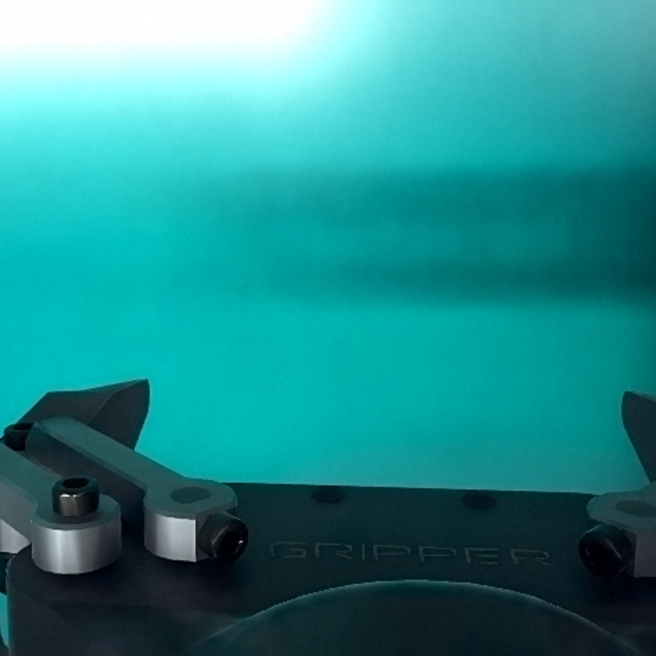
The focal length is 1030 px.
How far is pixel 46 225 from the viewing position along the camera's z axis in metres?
0.32

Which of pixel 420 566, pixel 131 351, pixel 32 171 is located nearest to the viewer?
pixel 420 566

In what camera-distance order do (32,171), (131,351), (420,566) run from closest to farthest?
(420,566) < (32,171) < (131,351)

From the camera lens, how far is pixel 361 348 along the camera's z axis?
0.34 meters

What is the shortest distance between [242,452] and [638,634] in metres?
0.25

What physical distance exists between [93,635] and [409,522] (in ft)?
0.14

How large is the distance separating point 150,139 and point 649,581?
0.23m

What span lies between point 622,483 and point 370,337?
103 millimetres

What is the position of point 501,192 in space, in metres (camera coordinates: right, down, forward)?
(0.055, -0.043, 0.324)

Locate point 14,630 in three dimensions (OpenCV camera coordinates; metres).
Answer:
(-0.035, 0.034, 0.116)

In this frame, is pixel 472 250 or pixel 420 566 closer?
pixel 420 566

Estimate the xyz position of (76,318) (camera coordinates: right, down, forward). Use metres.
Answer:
(-0.082, -0.003, 0.333)

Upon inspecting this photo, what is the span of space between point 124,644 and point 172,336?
9.20 inches

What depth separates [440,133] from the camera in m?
0.32

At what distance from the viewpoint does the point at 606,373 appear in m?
0.35

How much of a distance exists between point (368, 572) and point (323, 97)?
0.706 feet

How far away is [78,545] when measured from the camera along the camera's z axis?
4.52 inches

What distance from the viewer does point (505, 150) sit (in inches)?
12.56

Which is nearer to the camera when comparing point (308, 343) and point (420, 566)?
point (420, 566)

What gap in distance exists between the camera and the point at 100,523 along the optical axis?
4.56 inches

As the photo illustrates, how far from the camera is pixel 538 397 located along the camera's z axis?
1.148 ft

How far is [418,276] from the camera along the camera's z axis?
33.3 centimetres

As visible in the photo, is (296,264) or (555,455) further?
(555,455)
